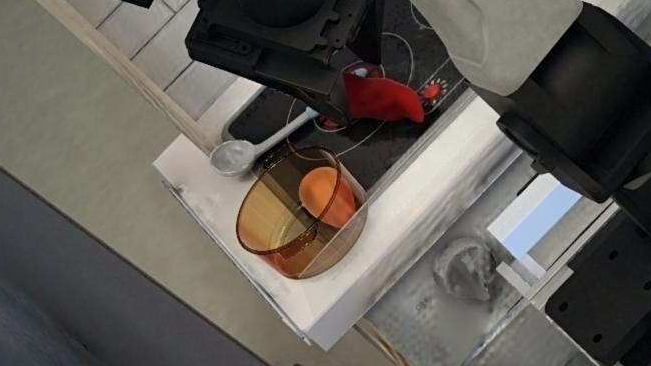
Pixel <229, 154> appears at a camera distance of 6.4 feet.
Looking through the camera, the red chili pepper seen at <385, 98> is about 6.1 feet away.
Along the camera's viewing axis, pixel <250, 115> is 6.5 feet out.
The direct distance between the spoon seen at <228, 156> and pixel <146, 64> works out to 0.3 feet.
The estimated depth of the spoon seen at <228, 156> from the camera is 6.4 feet.
